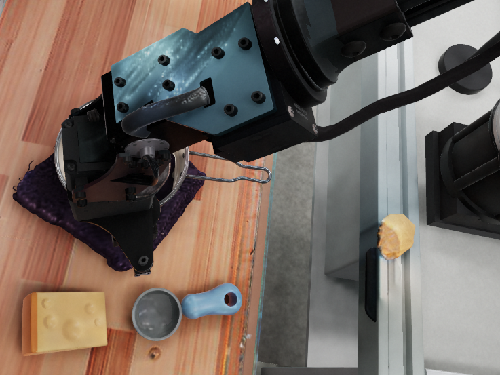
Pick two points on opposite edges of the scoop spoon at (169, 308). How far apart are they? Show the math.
Actual span ≈ 7.9 cm
Endpoints: (133, 322), (235, 286)
Apparent span = √((235 − 133)² + (322 − 286)²) = 108 px
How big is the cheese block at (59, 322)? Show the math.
Actual span ≈ 5.8 cm
Endpoints: (22, 324), (106, 321)
Apparent span = √((106 − 22)² + (324 − 321)²) = 84 px
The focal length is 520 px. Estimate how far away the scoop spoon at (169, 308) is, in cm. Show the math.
Depth = focal length × actual span / apparent span = 520 × 7.9 / 108 = 38.0 cm
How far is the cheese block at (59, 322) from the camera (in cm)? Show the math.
Depth = focal length × actual span / apparent span = 520 × 5.8 / 84 = 35.9 cm
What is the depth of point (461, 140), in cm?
43.7
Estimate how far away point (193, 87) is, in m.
0.194
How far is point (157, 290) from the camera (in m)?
0.378
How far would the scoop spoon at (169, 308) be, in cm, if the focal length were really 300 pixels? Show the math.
Depth = focal length × actual span / apparent span = 300 × 7.9 / 108 = 21.9 cm
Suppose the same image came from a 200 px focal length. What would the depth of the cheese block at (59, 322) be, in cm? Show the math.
Depth = focal length × actual span / apparent span = 200 × 5.8 / 84 = 13.8 cm
